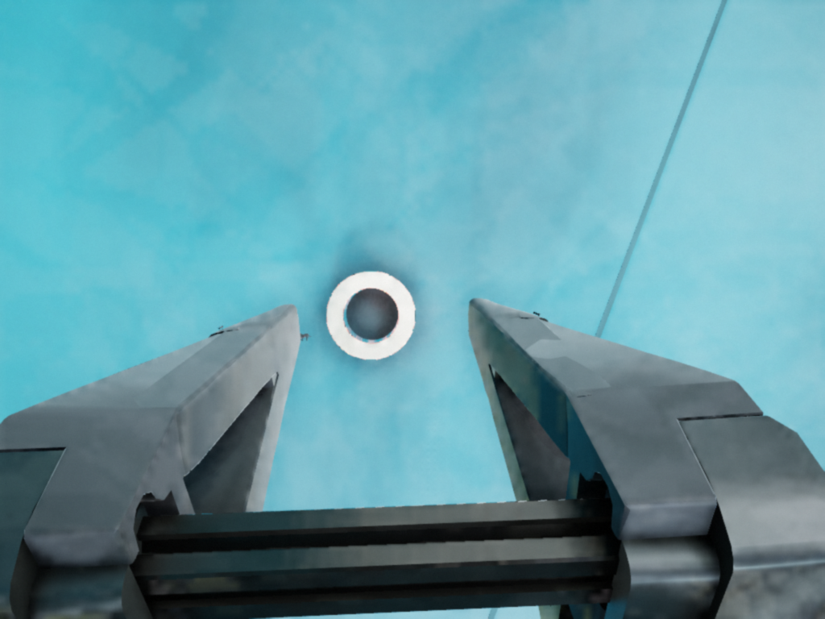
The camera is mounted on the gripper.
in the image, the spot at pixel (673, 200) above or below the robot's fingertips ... above
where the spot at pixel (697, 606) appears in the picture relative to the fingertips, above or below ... below
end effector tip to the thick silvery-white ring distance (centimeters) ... 2.3
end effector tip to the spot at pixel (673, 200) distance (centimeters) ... 9.6
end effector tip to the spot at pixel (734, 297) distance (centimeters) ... 10.8
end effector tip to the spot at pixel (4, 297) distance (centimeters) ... 11.5
